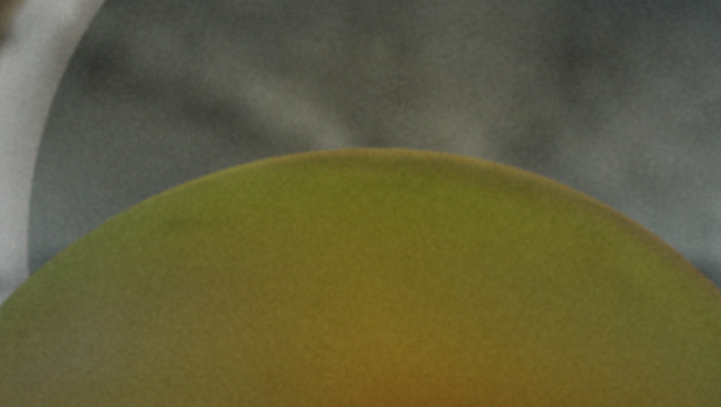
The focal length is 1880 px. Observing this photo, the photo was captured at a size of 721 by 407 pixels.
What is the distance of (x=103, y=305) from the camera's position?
13.2 centimetres

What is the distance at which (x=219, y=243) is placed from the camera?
5.25 inches

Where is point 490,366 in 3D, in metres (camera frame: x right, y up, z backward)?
(0.009, -0.011, -0.123)

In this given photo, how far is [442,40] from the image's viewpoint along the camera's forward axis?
0.197 meters

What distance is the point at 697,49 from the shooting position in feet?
0.646

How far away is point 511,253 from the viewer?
132 mm

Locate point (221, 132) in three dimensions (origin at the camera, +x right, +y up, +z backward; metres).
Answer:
(-0.015, 0.008, -0.199)

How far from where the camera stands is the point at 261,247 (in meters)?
0.132

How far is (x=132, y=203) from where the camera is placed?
0.660 feet

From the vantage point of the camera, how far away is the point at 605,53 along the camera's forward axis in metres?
0.197

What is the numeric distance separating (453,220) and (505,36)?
66 millimetres

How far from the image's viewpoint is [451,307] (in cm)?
12.6

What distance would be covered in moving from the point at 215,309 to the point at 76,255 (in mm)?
18

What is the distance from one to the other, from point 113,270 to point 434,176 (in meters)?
0.025

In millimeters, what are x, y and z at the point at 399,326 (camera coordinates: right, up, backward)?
(3, -8, -125)

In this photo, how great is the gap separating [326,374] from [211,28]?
0.082 metres
